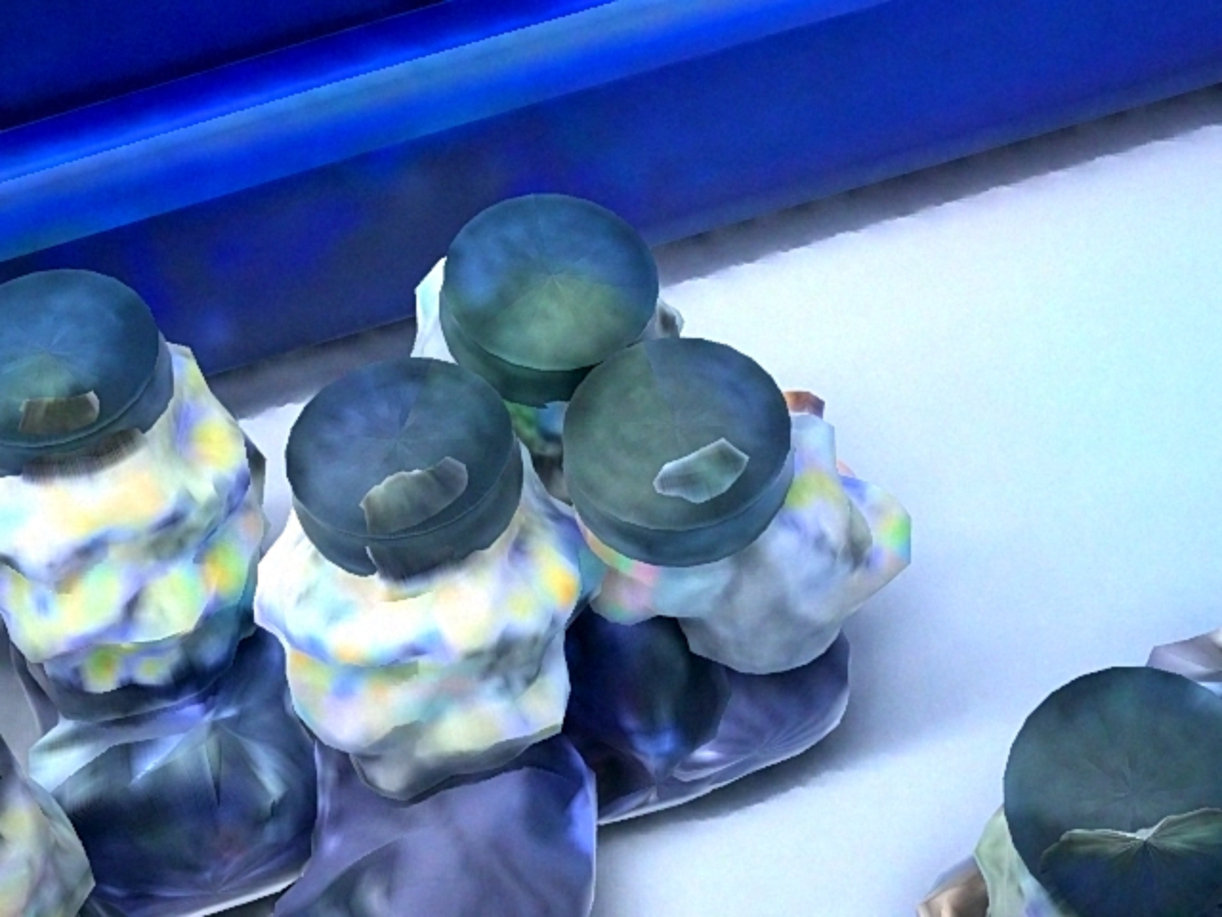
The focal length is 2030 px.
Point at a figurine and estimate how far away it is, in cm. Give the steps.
Pixel: (699, 455)
Opposite edges: (593, 609), (858, 479)
Apparent size = sqrt((858 - 593)**2 + (609 - 479)**2) = 295 px
Actual size ~ 3.8 cm
Distance = focal length * actual size / apparent size = 2030 * 3.8 / 295 = 26.1 cm
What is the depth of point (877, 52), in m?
0.326
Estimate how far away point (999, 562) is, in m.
0.306
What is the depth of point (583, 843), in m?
0.264
